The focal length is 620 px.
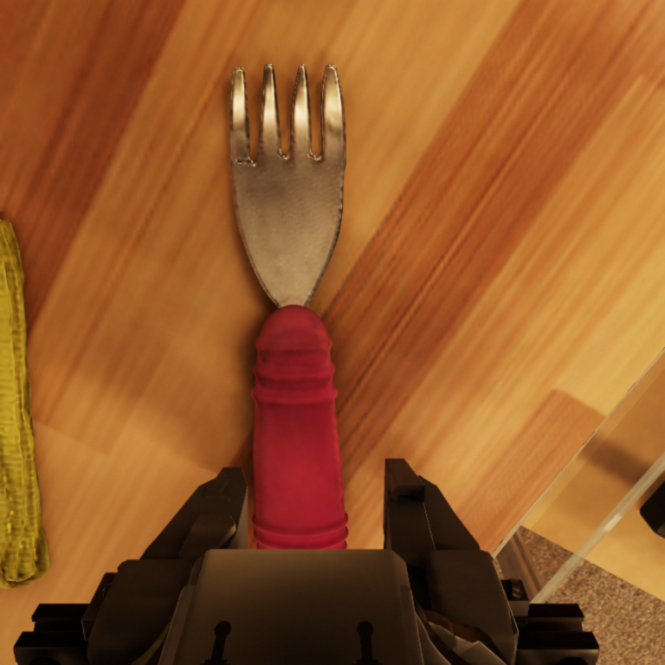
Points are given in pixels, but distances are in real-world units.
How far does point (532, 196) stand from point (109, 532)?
14.1 centimetres

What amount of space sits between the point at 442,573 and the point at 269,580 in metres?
0.040

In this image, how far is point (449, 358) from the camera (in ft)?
0.505

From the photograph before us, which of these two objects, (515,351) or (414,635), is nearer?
(414,635)

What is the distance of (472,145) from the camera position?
0.137 meters

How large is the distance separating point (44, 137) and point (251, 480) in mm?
97

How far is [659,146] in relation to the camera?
0.138 meters

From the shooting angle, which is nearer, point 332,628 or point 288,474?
point 332,628

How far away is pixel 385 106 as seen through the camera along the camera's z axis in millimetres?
134

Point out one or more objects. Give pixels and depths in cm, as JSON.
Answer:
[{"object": "fork", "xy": [283, 192], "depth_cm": 13.8}]

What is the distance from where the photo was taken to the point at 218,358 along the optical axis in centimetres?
15.3

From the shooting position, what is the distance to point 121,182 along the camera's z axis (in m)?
0.139

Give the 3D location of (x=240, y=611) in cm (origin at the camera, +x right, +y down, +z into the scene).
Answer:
(-1.0, 3.1, 6.9)

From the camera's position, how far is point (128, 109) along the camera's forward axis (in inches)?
5.27

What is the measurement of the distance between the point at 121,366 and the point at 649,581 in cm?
64.5

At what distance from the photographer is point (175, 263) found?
14.5 centimetres

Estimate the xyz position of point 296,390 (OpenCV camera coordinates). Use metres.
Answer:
(-0.008, 0.013, 0.141)
